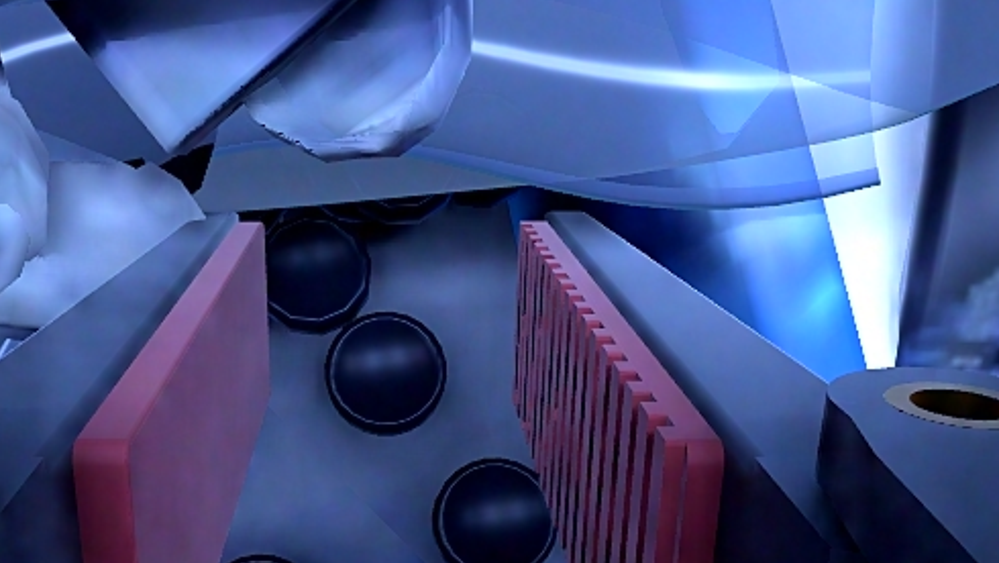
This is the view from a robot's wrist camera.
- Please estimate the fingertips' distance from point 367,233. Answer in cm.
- 3.2 centimetres
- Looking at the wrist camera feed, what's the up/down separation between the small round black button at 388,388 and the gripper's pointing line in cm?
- 1.4 centimetres down
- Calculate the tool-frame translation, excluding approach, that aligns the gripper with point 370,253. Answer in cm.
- 0.3 centimetres left and 0.1 centimetres up
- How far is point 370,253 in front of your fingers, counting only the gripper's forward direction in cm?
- 3.1 centimetres
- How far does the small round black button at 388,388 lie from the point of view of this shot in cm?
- 14.4 centimetres
